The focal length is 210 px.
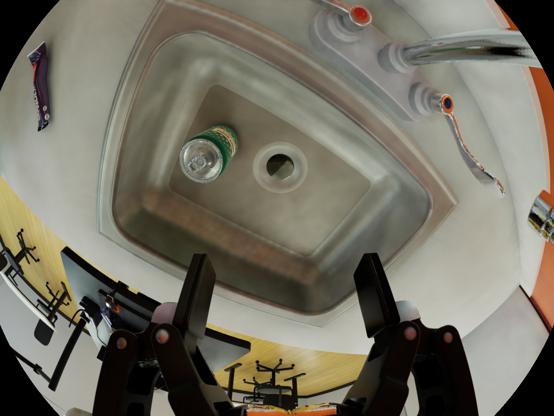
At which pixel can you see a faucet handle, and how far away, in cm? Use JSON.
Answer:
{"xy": [489, 181], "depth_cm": 12.2}

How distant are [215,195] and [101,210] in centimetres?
20.0

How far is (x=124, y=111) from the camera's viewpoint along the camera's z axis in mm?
175

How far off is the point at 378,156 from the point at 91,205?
0.463 metres

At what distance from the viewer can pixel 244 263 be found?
37.8 centimetres

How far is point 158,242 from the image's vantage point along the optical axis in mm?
300

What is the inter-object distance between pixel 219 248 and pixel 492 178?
41.1 centimetres

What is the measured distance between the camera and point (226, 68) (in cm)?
24.3

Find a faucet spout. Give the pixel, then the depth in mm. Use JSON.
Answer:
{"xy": [412, 52], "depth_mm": 94}

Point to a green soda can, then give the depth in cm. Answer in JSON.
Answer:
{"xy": [211, 144], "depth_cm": 21.5}

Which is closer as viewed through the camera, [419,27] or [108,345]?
[108,345]

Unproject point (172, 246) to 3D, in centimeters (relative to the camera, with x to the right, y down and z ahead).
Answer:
(-17.5, 6.5, 31.1)

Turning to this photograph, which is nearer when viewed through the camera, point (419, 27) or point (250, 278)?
point (419, 27)

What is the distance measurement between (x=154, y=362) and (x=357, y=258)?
364mm

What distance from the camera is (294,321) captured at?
0.365m

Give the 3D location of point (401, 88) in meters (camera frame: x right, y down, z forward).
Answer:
(0.117, -0.112, 0.147)

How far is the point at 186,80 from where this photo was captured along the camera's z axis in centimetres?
24.3

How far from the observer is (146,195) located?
0.327 meters

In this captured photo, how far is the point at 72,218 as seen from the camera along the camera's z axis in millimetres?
247

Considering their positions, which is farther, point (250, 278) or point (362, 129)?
point (250, 278)
